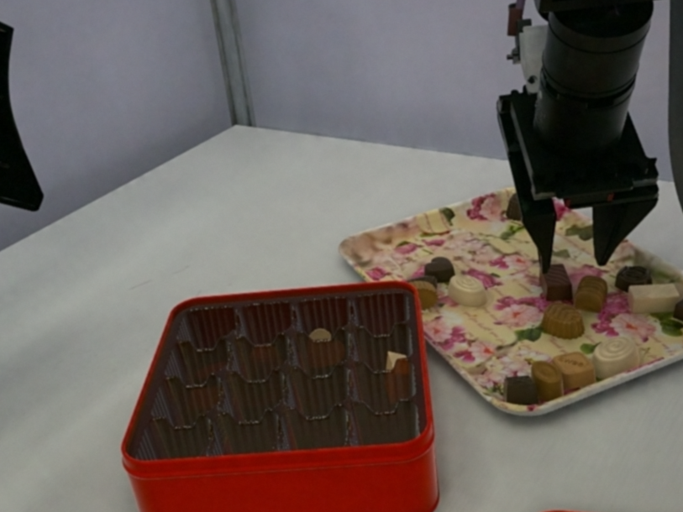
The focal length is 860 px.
Operator: Can you tell if the red chocolate box at pixel <202, 495> is more than 20 cm away from the camera? Write 1 for yes and 0 for no.
Robot: 1
Operator: Range to the dark rectangular chocolate at pixel <552, 284> in centimeters?
Robot: 68.3 cm.
Operator: What's the distance from my viewpoint to the white swirl chocolate at pixel <466, 289> in centimeters?
Robot: 69.5 cm.
